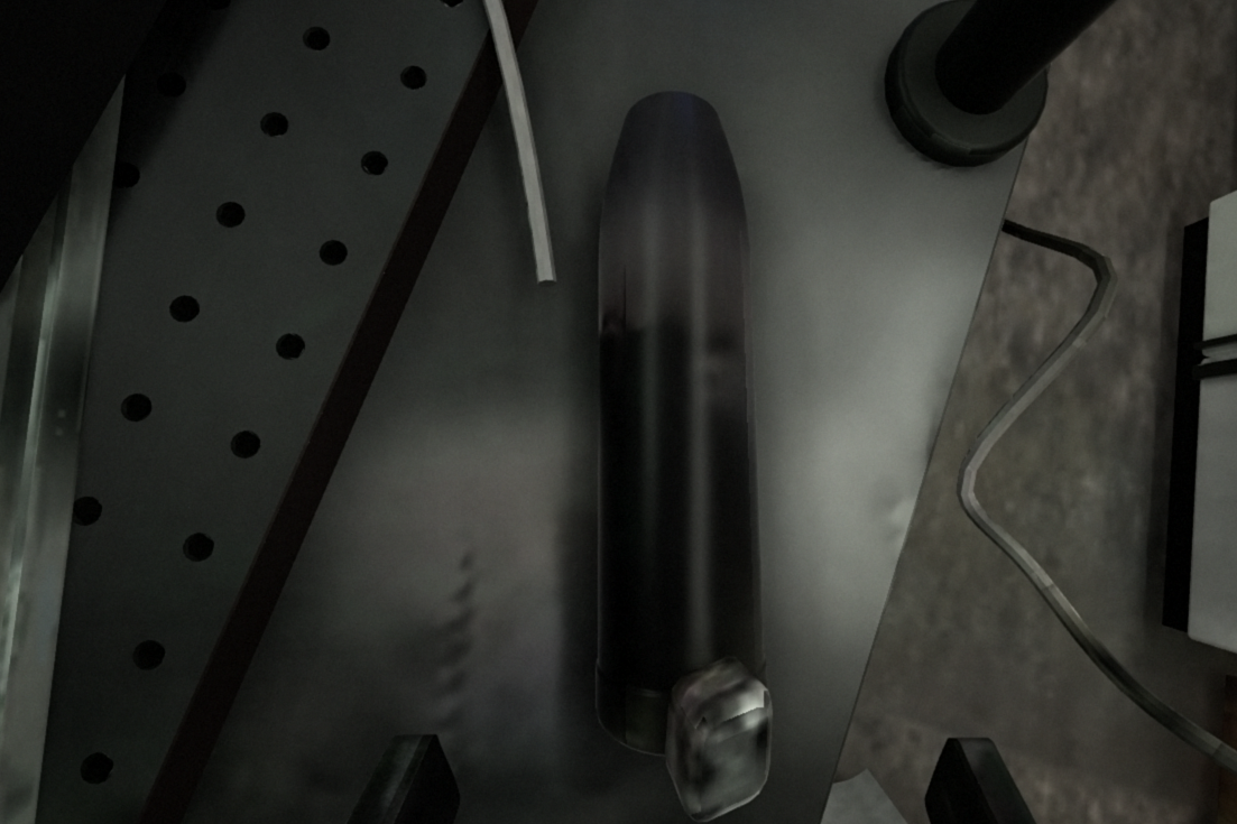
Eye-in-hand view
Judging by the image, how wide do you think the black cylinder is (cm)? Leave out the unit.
3.6
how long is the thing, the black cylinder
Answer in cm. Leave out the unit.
14.7
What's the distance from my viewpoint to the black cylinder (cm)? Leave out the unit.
8.6
